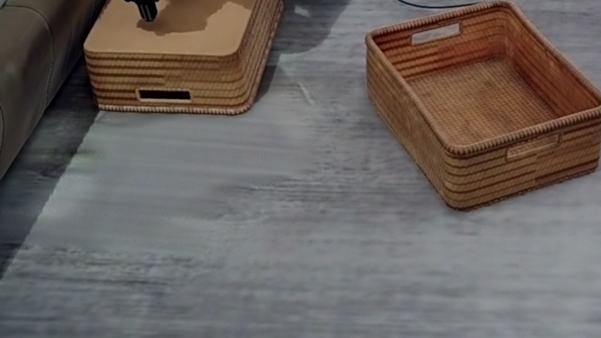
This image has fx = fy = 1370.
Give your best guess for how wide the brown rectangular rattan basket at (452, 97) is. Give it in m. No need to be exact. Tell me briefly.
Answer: Just about 0.3 m.
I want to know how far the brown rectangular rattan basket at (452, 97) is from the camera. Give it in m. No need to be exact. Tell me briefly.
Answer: I'd estimate 2.5 m.
